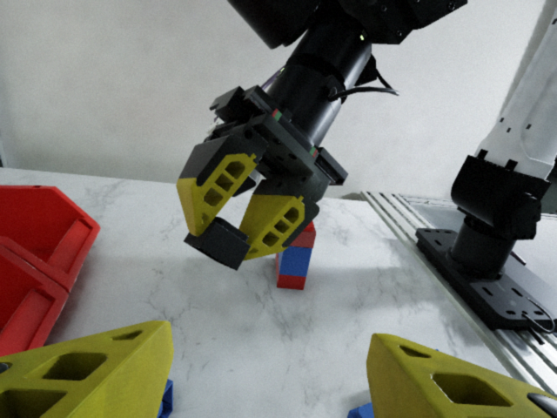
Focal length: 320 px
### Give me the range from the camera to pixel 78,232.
Roughly 35.3 cm.

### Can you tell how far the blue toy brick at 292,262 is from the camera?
The depth is 36.0 cm.

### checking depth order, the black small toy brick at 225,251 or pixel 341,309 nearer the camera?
Closer: the black small toy brick at 225,251

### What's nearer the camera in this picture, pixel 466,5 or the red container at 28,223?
The red container at 28,223, by the look of it.

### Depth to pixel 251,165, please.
20.4 cm from the camera.

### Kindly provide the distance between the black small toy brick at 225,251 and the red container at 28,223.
That's roughly 28.5 cm.

